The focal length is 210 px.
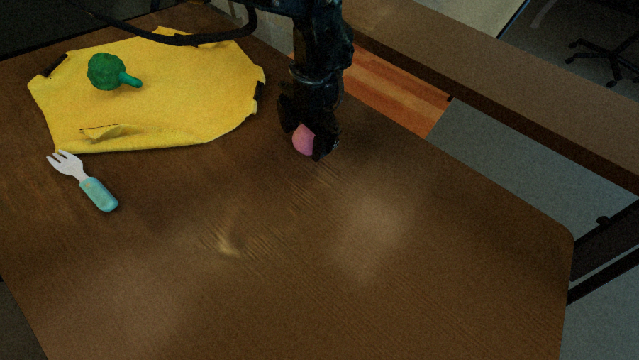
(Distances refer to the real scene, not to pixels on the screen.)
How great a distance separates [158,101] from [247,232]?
0.833ft

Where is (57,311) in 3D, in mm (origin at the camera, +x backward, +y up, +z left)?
(-204, -117, 234)

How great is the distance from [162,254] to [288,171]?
16.1cm

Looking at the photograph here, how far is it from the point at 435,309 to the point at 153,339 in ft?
0.881

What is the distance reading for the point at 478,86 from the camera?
0.631 feet

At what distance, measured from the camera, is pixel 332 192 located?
0.901ft

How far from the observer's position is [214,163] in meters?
0.283

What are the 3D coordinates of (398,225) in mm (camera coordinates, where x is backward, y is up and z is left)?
(-259, -55, -98)

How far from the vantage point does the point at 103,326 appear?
0.201 metres

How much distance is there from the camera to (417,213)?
0.880 ft

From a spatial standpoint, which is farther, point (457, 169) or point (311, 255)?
point (457, 169)

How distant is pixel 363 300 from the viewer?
0.725 ft

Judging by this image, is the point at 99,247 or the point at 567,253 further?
the point at 567,253

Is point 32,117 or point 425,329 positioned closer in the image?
point 425,329

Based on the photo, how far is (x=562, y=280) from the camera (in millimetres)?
240

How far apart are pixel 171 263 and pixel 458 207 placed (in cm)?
34.4

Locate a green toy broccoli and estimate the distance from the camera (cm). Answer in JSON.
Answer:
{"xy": [109, 74], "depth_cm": 29.8}

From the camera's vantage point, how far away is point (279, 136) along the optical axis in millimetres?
311
